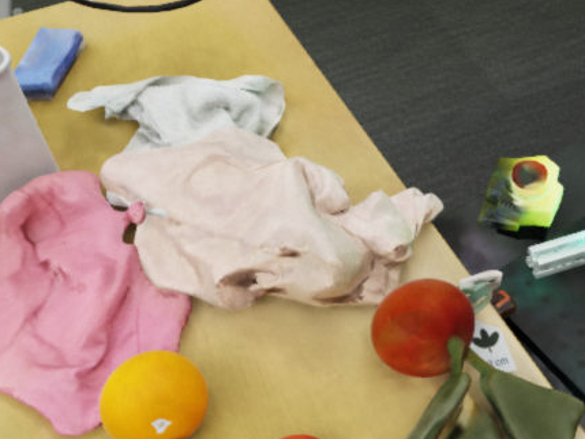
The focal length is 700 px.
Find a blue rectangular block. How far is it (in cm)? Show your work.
Pixel: (55, 49)
Endpoints: (27, 49), (67, 74)
Span in pixels = √((67 - 27)² + (74 - 49)²) = 47 px
Physical span ≈ 5.8 cm
Depth = focal length · physical span / span in pixels = 700 · 5.8 / 47 = 86.4 cm
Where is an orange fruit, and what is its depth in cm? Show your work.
Pixel: (177, 394)
Endpoints: (99, 400), (208, 400)
Span in pixels = 208 - 99 = 109 px
Physical span ≈ 7.5 cm
Depth = focal length · physical span / span in pixels = 700 · 7.5 / 109 = 48.2 cm
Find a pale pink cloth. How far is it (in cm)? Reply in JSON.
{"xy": [240, 205], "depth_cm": 59.9}
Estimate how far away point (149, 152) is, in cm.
66.7
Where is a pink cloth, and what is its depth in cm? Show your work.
Pixel: (64, 259)
Endpoints: (20, 402), (124, 211)
Span in pixels = √((124 - 20)² + (402 - 211)²) = 217 px
Physical span ≈ 18.9 cm
Depth = focal length · physical span / span in pixels = 700 · 18.9 / 217 = 61.0 cm
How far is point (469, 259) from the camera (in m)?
0.75
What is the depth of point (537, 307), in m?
0.69
